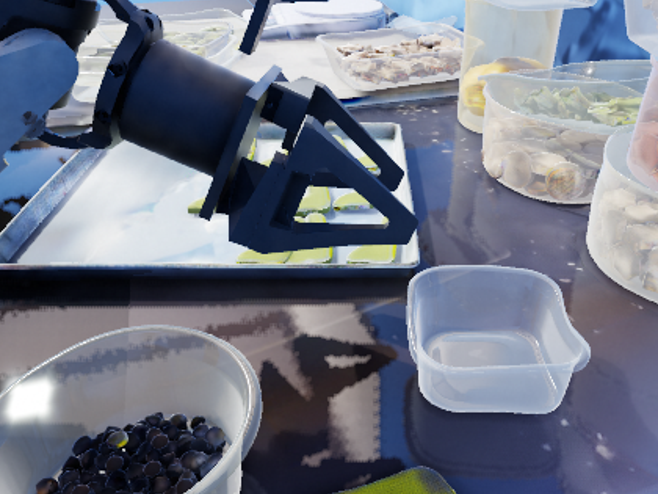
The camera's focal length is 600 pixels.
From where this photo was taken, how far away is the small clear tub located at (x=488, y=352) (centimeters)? ~35.8 cm
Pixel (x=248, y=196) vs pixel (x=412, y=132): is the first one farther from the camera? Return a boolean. false
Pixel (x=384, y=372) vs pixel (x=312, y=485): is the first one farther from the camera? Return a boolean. true
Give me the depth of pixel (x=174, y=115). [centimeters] ~30.4 cm
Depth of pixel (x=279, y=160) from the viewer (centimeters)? ~27.6 cm
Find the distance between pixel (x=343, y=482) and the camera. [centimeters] ~29.2 cm
